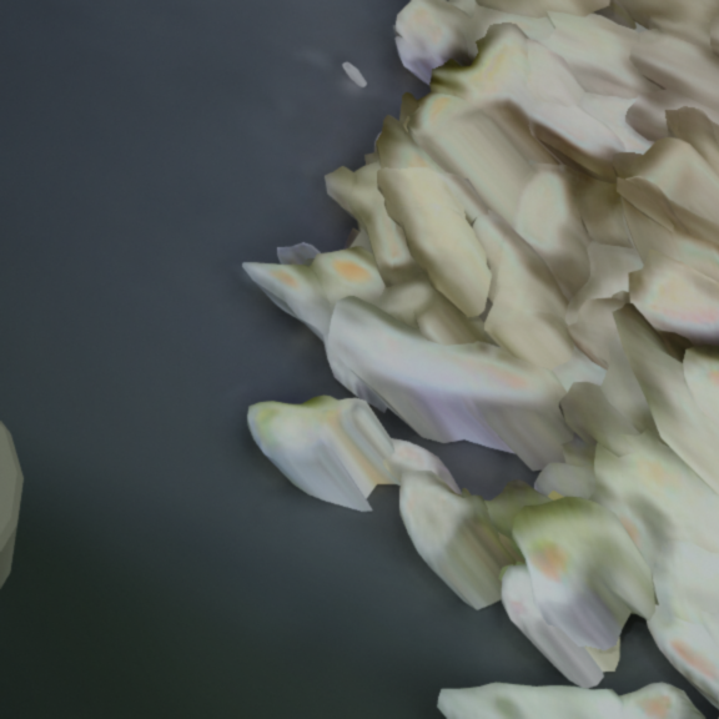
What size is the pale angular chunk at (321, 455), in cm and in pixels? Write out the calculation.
Physical size ~ 2.8 cm
Endpoints: (271, 460), (394, 448)
Size in pixels = sqrt((394 - 271)**2 + (460 - 448)**2) = 124 px
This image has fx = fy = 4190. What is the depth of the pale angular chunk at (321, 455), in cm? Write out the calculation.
Distance = focal length * physical size / size in pixels = 4190 * 2.8 / 124 = 94.6 cm
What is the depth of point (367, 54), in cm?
104.6
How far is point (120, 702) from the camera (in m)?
0.89
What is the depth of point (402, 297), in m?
0.97
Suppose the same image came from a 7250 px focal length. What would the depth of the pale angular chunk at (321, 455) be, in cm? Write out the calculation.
Distance = focal length * physical size / size in pixels = 7250 * 2.8 / 124 = 163.7 cm
